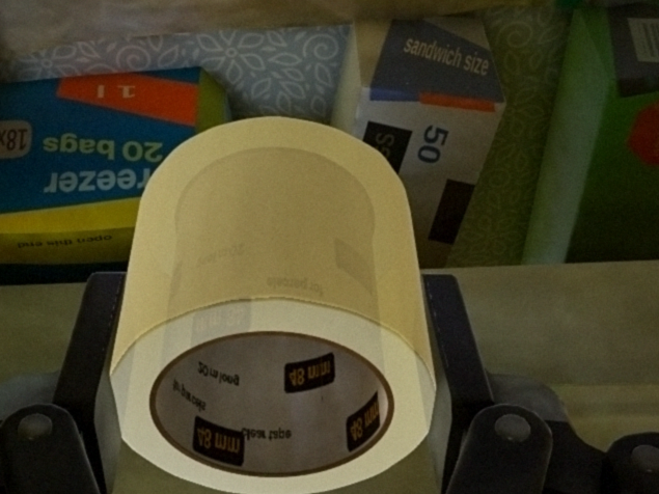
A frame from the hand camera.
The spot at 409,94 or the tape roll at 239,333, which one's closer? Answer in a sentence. Measured from the camera, the closer of the tape roll at 239,333 and the spot at 409,94 is the tape roll at 239,333.
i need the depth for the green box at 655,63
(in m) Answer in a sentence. The green box at 655,63 lies at roughly 0.299 meters from the camera.
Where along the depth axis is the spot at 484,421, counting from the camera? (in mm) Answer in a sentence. The z-distance from the camera to the spot at 484,421 is 134 millimeters.
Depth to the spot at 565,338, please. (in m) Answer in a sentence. The z-distance from the camera to the spot at 565,338 is 0.266 meters.
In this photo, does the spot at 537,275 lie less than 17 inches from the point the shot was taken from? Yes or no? yes
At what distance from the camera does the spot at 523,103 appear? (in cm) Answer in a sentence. The spot at 523,103 appears at a camera distance of 36.2 centimeters.
